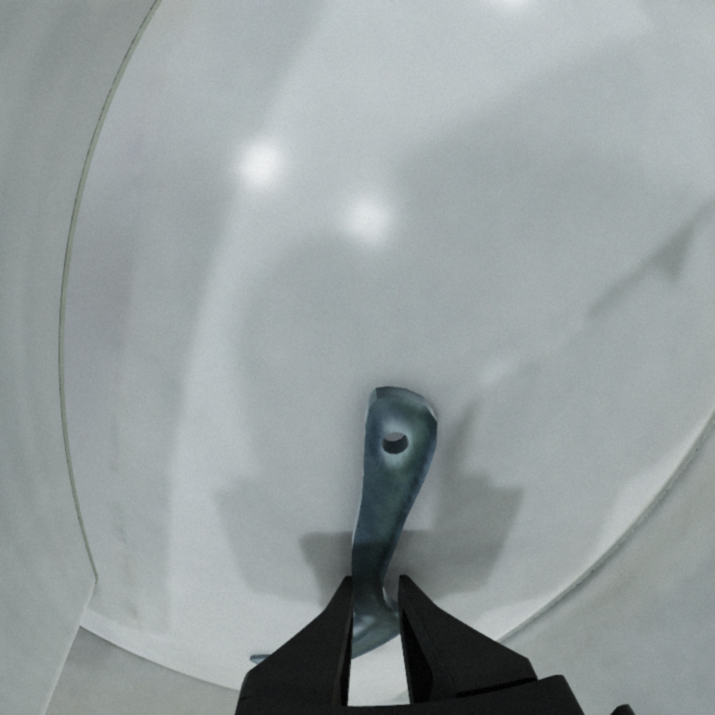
The distance from the camera to pixel (566, 593) is 135 millimeters.
The distance from the camera to pixel (43, 358) is 75 millimeters.
The camera's distance to pixel (664, 506) comes out to 106 millimeters.
Out of pixel (534, 647) and pixel (135, 47), the one further from the camera is pixel (534, 647).
The actual distance between pixel (534, 647) and pixel (566, 593) is close to 37 millimeters.
Pixel (615, 548) sits 122 millimeters from the camera.
